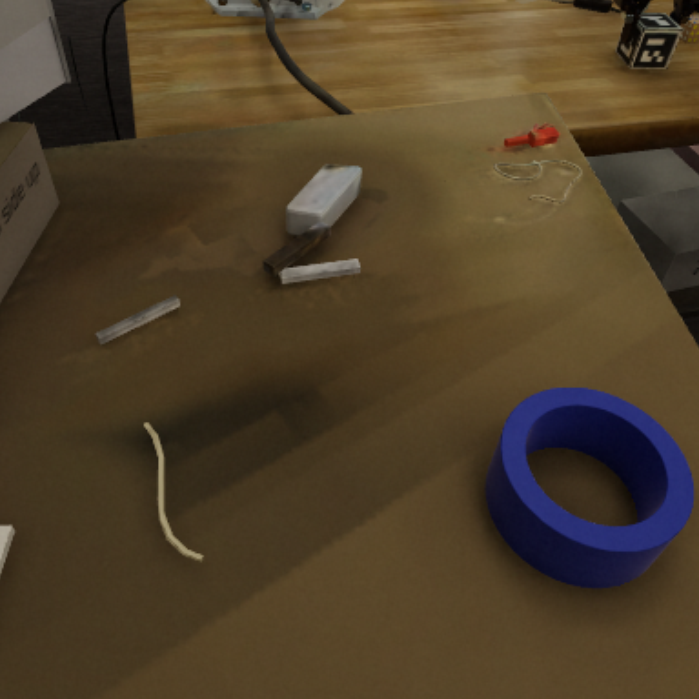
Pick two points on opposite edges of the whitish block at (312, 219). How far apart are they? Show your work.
True size: about 4.2 cm
Edge pixels: (291, 200), (329, 234)
Size in pixels = sqrt((329 - 291)^2 + (234 - 200)^2) = 51 px
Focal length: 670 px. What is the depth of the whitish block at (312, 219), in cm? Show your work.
Distance from the camera = focal length * true size / size in pixels = 670 * 4.2 / 51 = 55.2 cm
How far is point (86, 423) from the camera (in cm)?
42.9
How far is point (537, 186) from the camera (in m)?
0.633
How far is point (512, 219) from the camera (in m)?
0.596
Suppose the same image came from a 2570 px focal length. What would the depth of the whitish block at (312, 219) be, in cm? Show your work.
Distance from the camera = focal length * true size / size in pixels = 2570 * 4.2 / 51 = 211.6 cm
